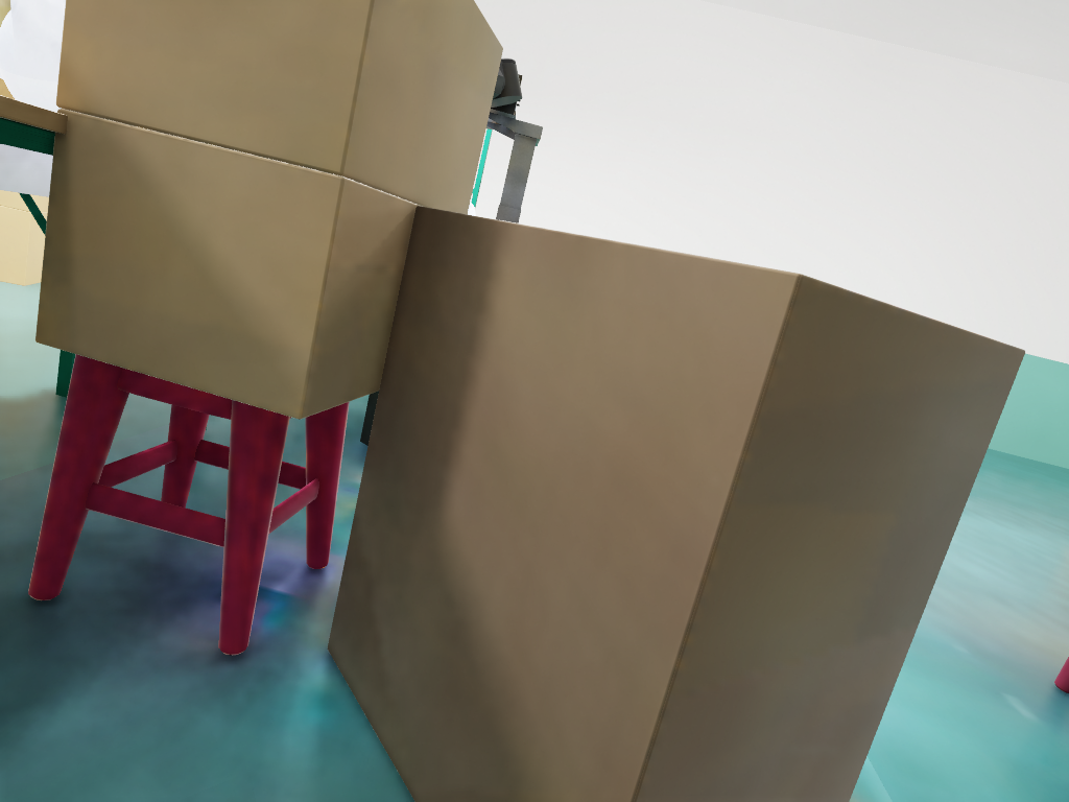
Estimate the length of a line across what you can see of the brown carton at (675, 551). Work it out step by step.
True size ≈ 78.0 cm
Opposite edges: (359, 487), (927, 602)
Size in the image = √((927 − 359)² + (602 − 487)²) = 580 px
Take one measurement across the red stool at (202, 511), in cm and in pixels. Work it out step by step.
True size ≈ 48.6 cm
Opposite edges: (50, 480), (331, 537)
Size in the image = √((331 − 50)² + (537 − 480)²) = 287 px
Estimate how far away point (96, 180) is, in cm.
81.5
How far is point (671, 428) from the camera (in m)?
0.582
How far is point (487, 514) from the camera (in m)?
0.794
